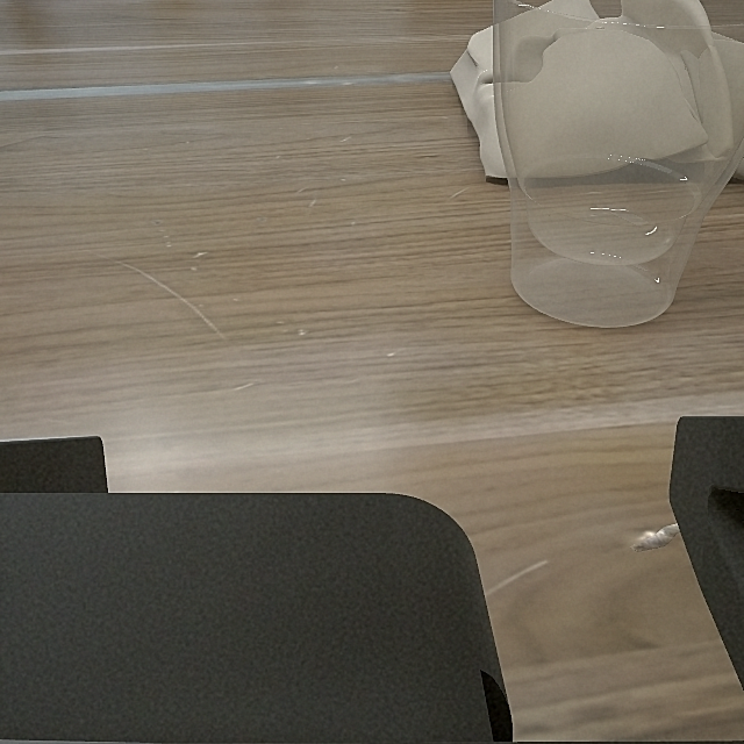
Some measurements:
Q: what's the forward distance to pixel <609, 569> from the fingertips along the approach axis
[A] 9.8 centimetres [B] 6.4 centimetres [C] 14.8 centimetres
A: [B]
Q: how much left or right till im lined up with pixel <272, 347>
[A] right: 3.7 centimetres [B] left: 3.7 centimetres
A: [B]
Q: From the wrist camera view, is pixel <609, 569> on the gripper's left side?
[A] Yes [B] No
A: [B]
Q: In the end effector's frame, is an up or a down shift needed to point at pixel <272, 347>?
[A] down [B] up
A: [A]
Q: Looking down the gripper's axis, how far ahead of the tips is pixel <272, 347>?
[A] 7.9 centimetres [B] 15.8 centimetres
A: [B]
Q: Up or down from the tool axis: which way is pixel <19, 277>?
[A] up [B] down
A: [B]
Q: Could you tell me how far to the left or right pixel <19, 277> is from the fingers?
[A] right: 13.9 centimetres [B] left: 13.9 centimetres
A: [B]
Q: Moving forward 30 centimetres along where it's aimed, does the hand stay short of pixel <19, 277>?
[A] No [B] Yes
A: [A]
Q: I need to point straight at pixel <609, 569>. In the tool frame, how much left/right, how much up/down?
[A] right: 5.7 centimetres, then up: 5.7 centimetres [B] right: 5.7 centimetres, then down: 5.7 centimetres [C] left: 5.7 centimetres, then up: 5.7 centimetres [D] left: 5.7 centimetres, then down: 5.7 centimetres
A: [B]
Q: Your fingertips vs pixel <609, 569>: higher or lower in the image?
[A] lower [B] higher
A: [B]
